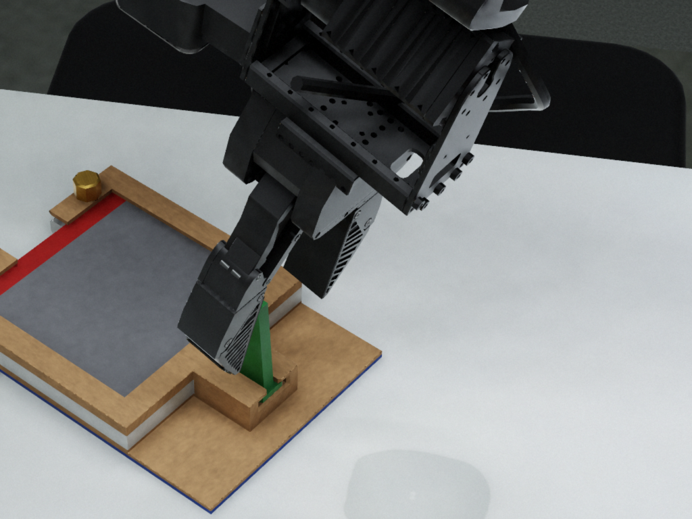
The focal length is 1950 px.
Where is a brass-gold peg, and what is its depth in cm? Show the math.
Pixel: (90, 185)
Opposite edges: (85, 170), (89, 202)
Size in pixels = sqrt((89 - 85)^2 + (202 - 170)^2) = 32 px
Actual size ≈ 1.9 cm
Distance from the camera = focal length * actual size / size in pixels = 1950 * 1.9 / 32 = 115.8 cm
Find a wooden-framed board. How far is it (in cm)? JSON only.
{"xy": [215, 444], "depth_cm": 103.1}
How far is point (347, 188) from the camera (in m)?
0.835
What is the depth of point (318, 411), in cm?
105.2
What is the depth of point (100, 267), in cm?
110.0
